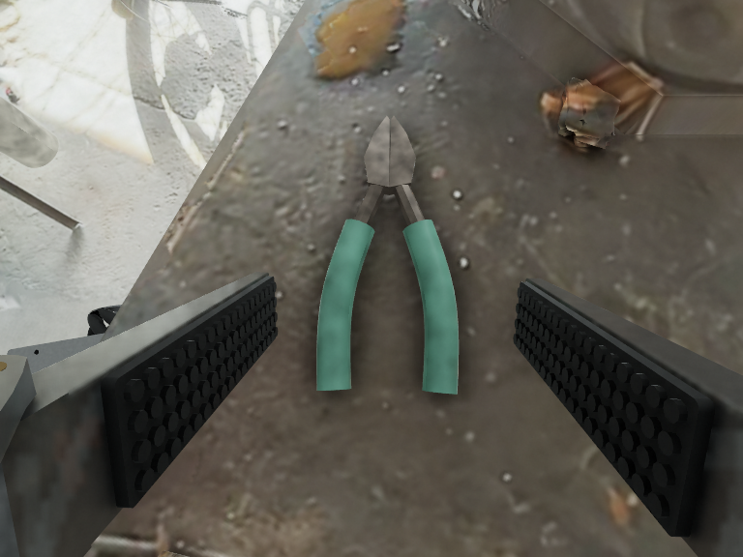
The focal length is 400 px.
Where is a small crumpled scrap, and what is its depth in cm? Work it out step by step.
Pixel: (583, 109)
Endpoints: (582, 146), (593, 85)
Size in the image = sqrt((593 - 582)^2 + (146 - 85)^2) = 62 px
Actual size ≈ 2.6 cm
Depth = focal length * actual size / size in the image = 400 * 2.6 / 62 = 16.8 cm
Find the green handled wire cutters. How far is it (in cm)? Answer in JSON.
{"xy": [426, 235], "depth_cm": 15.9}
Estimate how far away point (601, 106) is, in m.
0.17
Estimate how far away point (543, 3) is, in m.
0.17
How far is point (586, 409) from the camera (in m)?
0.08
